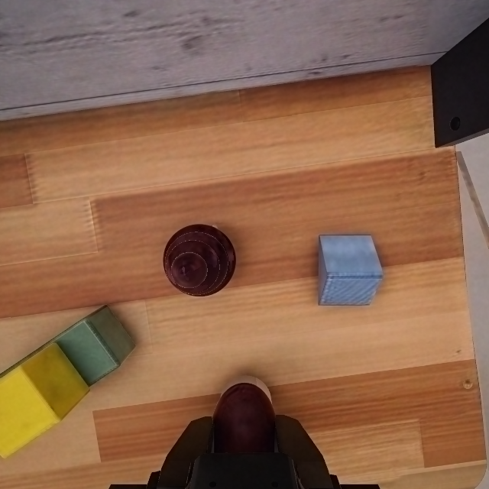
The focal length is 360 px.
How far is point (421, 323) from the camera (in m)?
0.203
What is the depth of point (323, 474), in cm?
12.7
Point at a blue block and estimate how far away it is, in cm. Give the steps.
Position in the image: (359, 282)
Endpoints: (350, 234), (350, 305)
Apparent size = 305 - 234 = 71 px
Actual size: about 3.9 cm
Distance from the camera = focal length * actual size / apparent size = 360 * 3.9 / 71 = 19.8 cm
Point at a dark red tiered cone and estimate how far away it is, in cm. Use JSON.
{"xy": [191, 258], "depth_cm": 12.8}
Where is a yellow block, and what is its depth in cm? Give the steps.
Position in the image: (29, 397)
Endpoints: (10, 371), (49, 428)
Apparent size = sqrt((49 - 10)^2 + (428 - 371)^2) = 69 px
Actual size: about 2.8 cm
Distance from the camera = focal length * actual size / apparent size = 360 * 2.8 / 69 = 14.6 cm
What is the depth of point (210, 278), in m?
0.140
